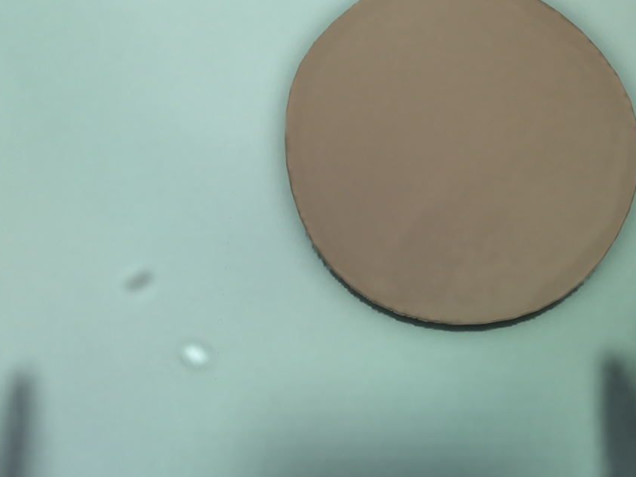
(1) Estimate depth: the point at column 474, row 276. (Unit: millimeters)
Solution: Around 120 millimeters.
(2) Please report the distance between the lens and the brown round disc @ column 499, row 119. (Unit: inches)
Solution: The camera is 4.8 inches from the brown round disc @ column 499, row 119.
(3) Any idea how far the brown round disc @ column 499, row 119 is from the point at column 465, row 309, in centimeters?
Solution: Roughly 3.0 centimeters.
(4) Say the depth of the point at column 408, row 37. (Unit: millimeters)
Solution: Close to 126 millimeters.
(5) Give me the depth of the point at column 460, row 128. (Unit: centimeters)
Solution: 12.3 centimeters or so.
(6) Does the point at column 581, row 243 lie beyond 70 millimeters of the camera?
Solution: Yep
